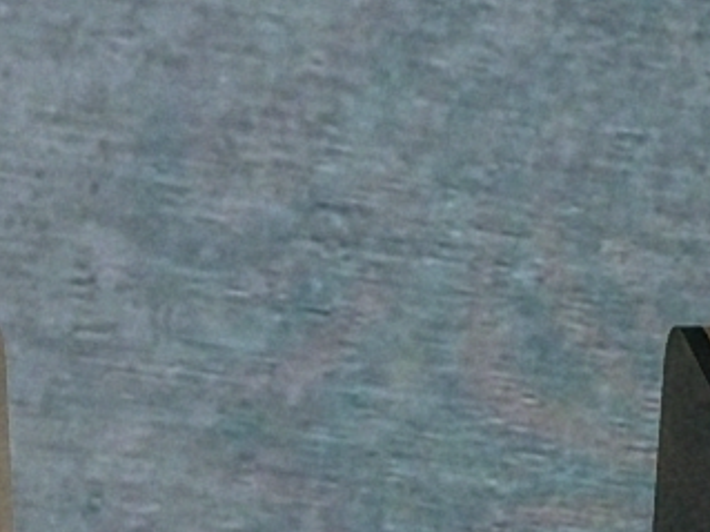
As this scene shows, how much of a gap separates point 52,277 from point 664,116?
119 millimetres

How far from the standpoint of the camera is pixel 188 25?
0.37m

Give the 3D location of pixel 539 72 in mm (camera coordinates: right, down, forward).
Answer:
(34, -36, 379)

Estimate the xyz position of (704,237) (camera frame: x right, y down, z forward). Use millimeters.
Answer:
(67, -6, 394)

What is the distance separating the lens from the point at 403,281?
15.47 inches

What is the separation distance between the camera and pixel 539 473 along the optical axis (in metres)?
0.41

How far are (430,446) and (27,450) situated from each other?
7.9 centimetres

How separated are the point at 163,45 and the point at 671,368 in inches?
9.46

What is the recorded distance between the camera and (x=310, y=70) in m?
0.38

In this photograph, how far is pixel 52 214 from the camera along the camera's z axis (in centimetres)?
38.3

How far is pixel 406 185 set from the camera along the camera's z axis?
0.39m

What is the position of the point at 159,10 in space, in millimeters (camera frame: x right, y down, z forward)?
(-36, -46, 370)

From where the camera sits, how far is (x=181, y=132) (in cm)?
37.9

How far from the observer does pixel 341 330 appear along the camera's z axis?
15.59 inches

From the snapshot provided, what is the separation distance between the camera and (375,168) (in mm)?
384
